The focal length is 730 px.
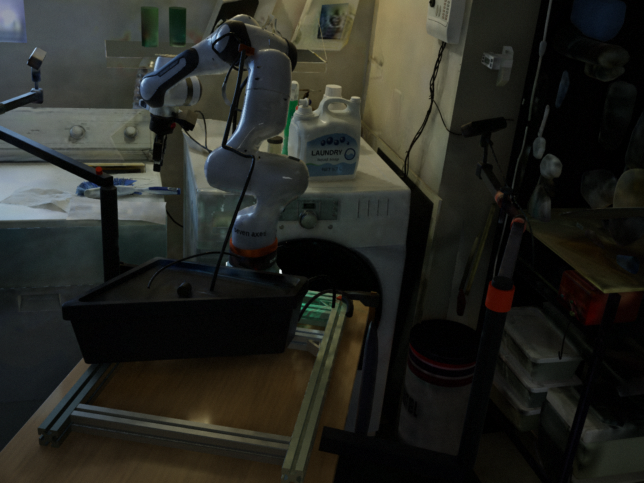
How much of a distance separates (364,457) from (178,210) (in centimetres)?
200.7

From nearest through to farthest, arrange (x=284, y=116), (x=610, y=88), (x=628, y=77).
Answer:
(x=284, y=116), (x=610, y=88), (x=628, y=77)

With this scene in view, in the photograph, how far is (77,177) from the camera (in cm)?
245.7

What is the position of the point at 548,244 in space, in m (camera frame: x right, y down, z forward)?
(0.687, 0.008, 2.219)

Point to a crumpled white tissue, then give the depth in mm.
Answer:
[29, 198], 2245 mm

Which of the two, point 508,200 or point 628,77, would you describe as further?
point 628,77

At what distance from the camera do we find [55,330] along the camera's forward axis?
88.72 inches

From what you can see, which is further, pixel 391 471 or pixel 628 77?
pixel 391 471

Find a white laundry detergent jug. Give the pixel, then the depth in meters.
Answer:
(334,149), 2.328 meters

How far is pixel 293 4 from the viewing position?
295.5 centimetres

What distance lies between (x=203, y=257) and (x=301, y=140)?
0.48m

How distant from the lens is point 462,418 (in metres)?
2.54

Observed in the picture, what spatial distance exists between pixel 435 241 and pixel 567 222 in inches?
16.99

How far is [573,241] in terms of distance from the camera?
7.399 ft

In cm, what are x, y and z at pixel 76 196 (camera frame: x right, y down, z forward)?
(-75.4, -13.7, 224.6)

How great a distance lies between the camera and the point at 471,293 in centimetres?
264.6

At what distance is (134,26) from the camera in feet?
9.28

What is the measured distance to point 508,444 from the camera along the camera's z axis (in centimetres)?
284.0

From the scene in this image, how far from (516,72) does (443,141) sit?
1.021 feet
